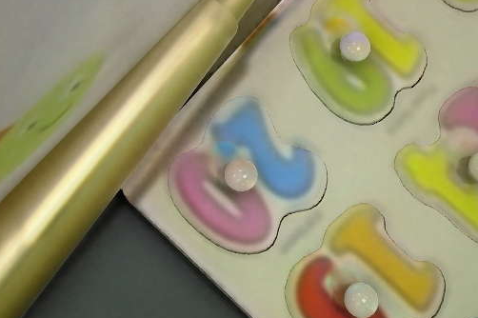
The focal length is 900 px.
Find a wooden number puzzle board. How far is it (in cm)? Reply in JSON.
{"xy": [254, 68], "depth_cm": 31.6}
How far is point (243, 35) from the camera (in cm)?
32.6
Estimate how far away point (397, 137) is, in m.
0.311
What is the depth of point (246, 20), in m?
0.328
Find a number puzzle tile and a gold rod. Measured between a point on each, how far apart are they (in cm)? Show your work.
Number puzzle tile: at (344, 57), depth: about 31.6 cm
Gold rod: at (73, 189), depth: about 27.8 cm
Gap across the image: about 10.0 cm
Depth gap = 31.6 - 27.8 = 3.8 cm
Distance = sqrt(gap across the image^2 + depth gap^2) = sqrt(10.0^2 + 3.8^2) = 10.7 cm
